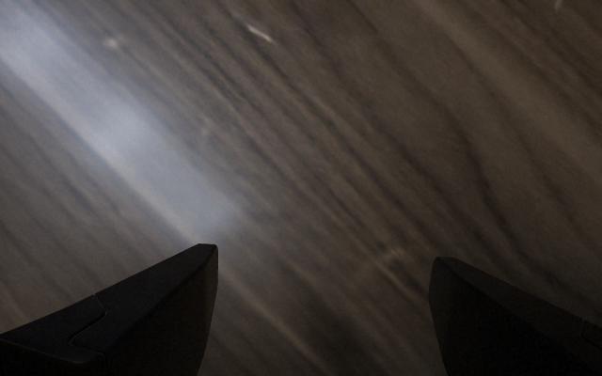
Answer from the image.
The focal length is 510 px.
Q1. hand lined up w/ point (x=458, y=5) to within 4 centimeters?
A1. Nope.

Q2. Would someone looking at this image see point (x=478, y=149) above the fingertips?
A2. Yep.

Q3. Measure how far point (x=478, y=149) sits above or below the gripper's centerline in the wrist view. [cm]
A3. Moving 1.2 centimeters up aligns it.

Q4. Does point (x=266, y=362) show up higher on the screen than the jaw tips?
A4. Nope.

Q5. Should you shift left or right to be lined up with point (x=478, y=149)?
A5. It's right for point (x=478, y=149).

